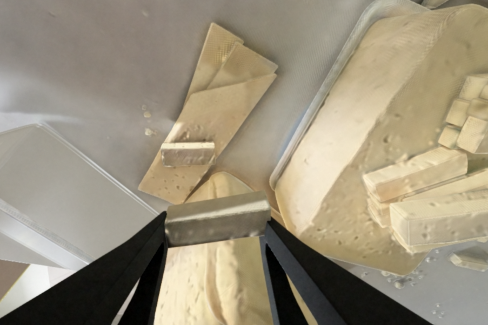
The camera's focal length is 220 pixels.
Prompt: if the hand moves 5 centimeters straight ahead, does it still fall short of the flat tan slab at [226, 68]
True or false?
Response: true

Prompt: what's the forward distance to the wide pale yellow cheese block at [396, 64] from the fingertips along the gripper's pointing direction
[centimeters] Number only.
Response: 4.5

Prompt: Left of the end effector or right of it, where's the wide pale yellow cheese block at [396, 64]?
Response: right

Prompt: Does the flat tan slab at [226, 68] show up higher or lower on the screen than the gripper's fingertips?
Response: higher

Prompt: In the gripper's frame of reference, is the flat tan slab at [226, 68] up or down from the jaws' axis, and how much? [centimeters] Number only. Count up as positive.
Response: 6.9

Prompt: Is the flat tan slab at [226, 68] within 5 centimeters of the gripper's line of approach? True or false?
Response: false

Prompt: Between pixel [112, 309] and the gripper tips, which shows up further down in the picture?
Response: pixel [112, 309]

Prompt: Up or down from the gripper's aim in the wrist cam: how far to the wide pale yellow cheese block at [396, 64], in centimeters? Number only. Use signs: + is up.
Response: 7.4

